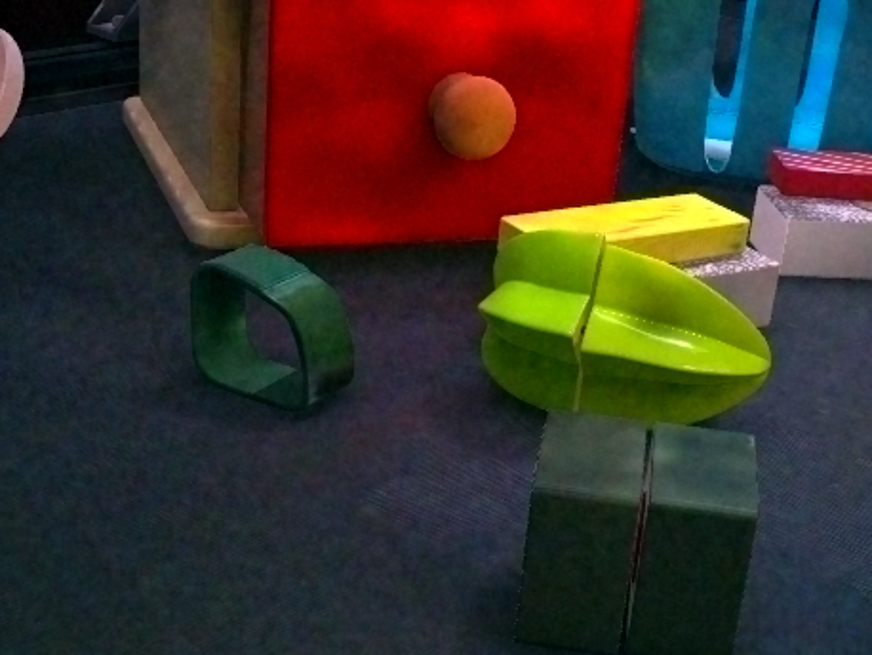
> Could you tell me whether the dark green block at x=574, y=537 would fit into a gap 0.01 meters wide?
No.
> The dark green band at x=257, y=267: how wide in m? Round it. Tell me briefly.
I'd say 0.04 meters.
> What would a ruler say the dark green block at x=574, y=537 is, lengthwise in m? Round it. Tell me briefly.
It measures roughly 0.05 meters.
